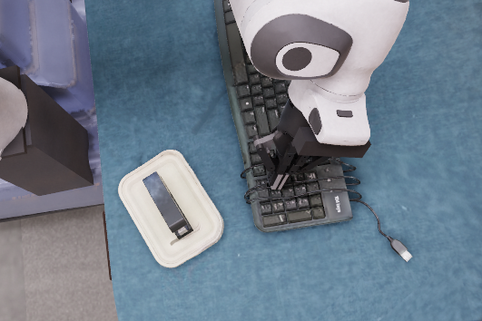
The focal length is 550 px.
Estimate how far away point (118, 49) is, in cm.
100.1
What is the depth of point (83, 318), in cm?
166.2
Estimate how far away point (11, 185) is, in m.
1.356
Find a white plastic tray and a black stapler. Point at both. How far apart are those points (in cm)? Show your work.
White plastic tray: at (156, 238), depth ~ 90.2 cm
Black stapler: at (175, 220), depth ~ 84.6 cm
Gap in the image plane ~ 4.6 cm
Depth gap = 90.2 - 84.6 = 5.6 cm
Distance = sqrt(gap in the image plane**2 + depth gap**2) = sqrt(4.6**2 + 5.6**2) = 7.2 cm
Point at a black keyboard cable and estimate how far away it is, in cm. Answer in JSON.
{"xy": [395, 247], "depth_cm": 82.7}
